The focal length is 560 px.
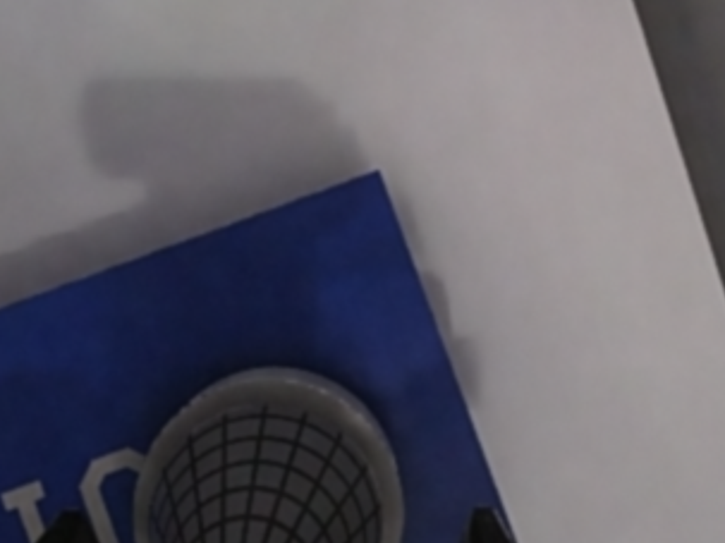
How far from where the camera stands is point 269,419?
11.7 centimetres

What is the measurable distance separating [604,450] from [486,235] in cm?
8.3

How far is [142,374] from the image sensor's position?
13.6cm

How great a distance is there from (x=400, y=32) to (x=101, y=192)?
116 mm

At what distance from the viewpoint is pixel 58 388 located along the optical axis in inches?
5.33

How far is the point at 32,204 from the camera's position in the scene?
0.185m

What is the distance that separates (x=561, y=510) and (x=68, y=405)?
0.158 metres

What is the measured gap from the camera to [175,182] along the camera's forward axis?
0.611ft

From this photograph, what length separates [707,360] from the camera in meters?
0.195

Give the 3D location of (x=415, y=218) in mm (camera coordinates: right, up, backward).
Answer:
(17, 19, -190)

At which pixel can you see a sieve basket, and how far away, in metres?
[295, 462], 0.109 metres

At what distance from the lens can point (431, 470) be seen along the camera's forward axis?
0.459ft

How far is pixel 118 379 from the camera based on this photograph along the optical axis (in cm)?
13.6

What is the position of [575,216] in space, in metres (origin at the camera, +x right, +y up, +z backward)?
(0.072, 0.020, -0.192)
